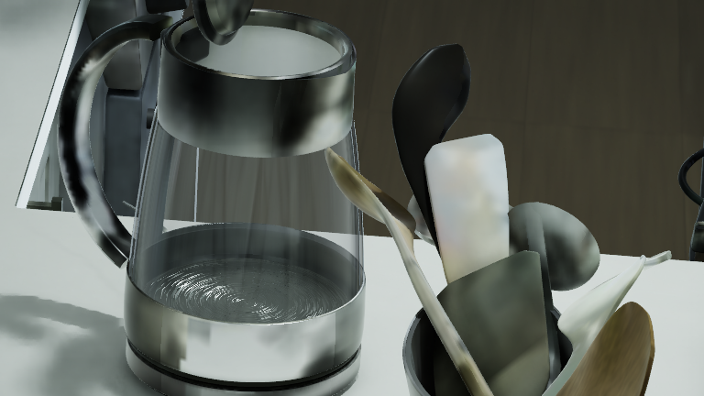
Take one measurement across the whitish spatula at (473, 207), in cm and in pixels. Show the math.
Real size ≈ 4.7 cm
Opposite edges: (432, 215), (508, 201)
Apparent size = √((508 - 432)² + (215 - 201)²) = 77 px
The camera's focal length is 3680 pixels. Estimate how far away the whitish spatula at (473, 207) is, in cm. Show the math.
Distance = focal length · real size / apparent size = 3680 · 4.7 / 77 = 224.6 cm
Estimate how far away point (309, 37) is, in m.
2.37
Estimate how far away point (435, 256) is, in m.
2.58
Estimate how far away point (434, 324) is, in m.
2.18
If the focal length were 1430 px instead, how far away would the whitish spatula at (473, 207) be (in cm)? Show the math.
Distance = focal length · real size / apparent size = 1430 · 4.7 / 77 = 87.3 cm
